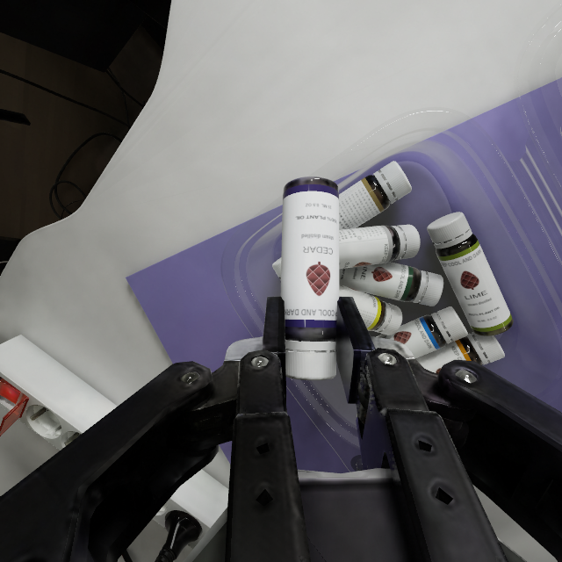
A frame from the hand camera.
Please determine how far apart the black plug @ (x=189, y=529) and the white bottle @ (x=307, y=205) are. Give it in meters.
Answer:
0.327 m
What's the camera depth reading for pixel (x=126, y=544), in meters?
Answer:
0.070 m
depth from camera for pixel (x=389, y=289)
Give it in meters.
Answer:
0.203 m
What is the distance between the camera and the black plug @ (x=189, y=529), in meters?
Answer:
0.297 m
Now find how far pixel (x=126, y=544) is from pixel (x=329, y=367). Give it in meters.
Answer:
0.076 m
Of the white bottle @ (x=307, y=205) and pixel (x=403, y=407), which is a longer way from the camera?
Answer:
the white bottle @ (x=307, y=205)
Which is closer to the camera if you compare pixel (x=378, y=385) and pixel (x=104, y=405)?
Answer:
pixel (x=378, y=385)
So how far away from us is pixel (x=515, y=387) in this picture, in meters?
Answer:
0.078 m
